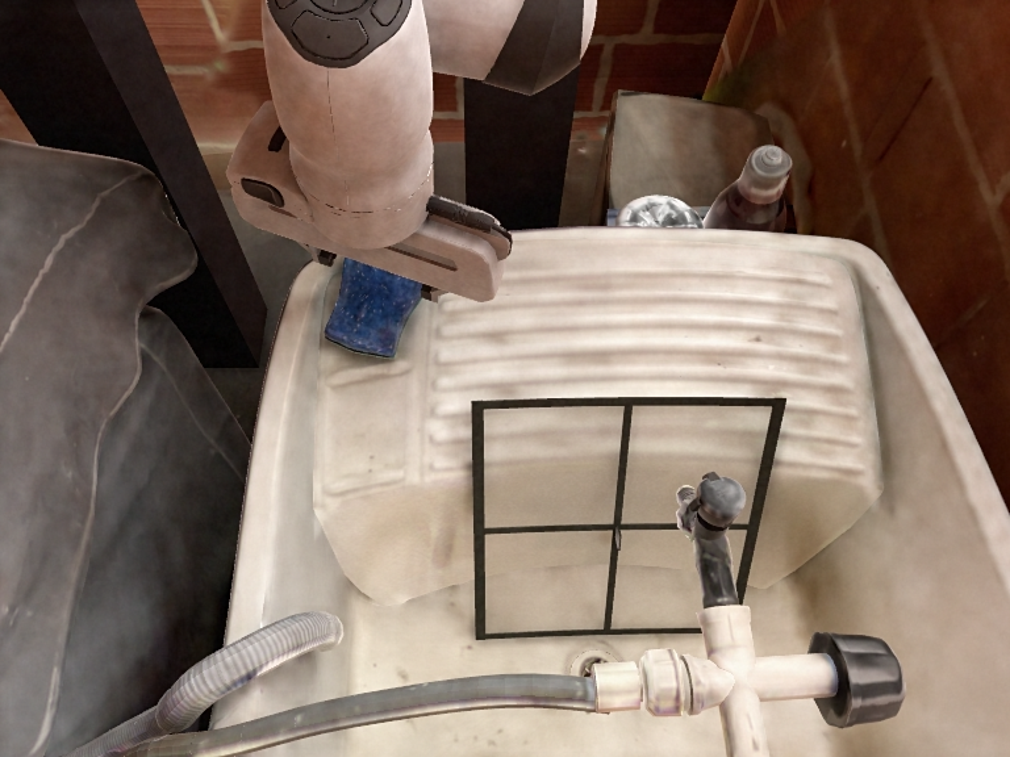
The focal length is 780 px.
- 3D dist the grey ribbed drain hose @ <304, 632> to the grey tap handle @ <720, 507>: 27.1 centimetres
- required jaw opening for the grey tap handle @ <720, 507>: 2.5 centimetres
